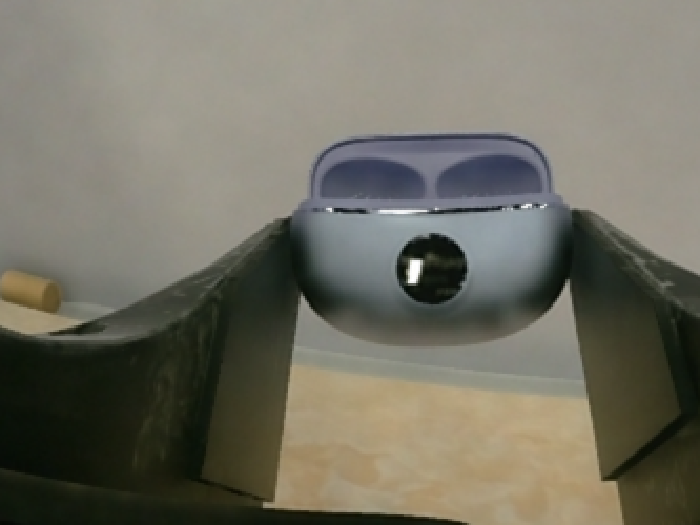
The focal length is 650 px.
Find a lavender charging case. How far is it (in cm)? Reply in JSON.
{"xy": [444, 274], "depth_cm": 13.2}
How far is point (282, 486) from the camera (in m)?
0.323
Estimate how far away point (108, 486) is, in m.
0.062
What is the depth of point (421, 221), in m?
0.135
